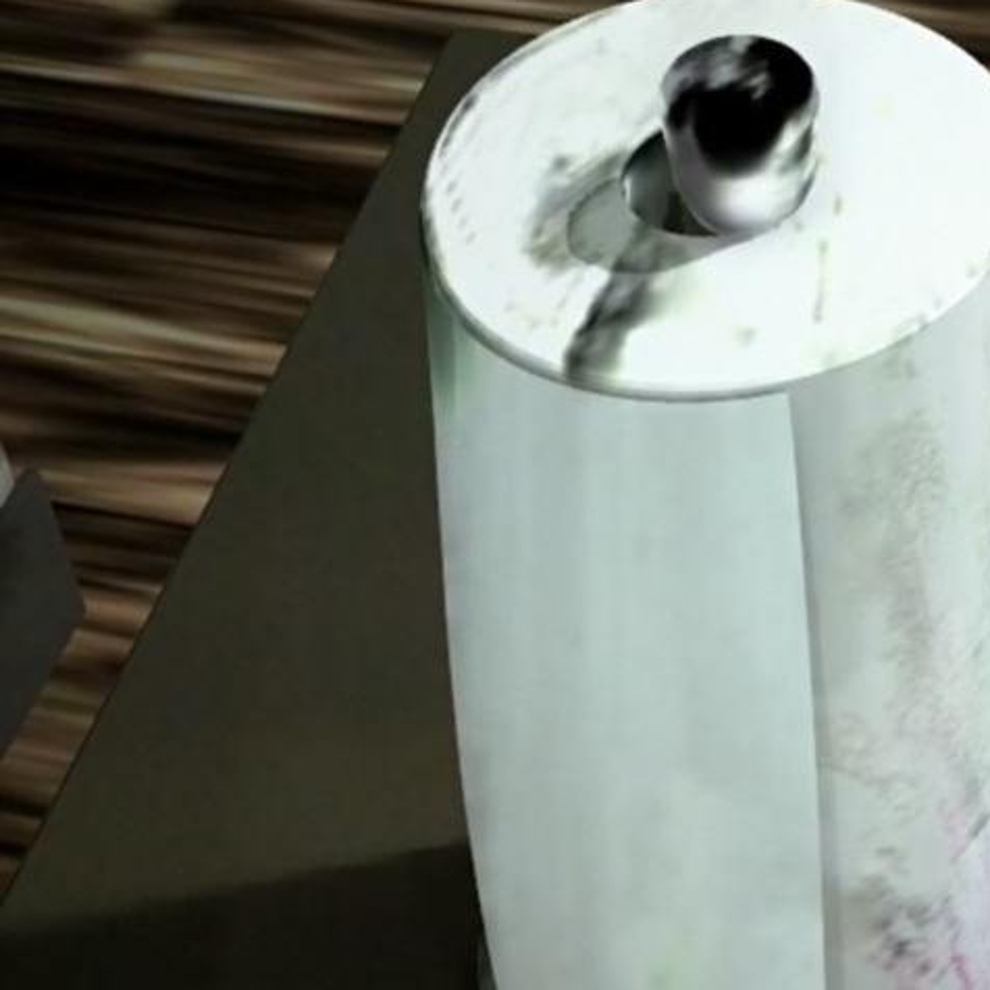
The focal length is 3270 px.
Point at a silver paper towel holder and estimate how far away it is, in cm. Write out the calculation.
Position in the image: (708, 107)
Edges: (738, 35), (738, 232)
Apparent size = 232 − 35 = 197 px
Physical size ≈ 4.3 cm
Depth = focal length × physical size / apparent size = 3270 × 4.3 / 197 = 71.4 cm
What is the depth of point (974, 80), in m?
0.752
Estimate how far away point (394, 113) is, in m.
2.687
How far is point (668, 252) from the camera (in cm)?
72.1
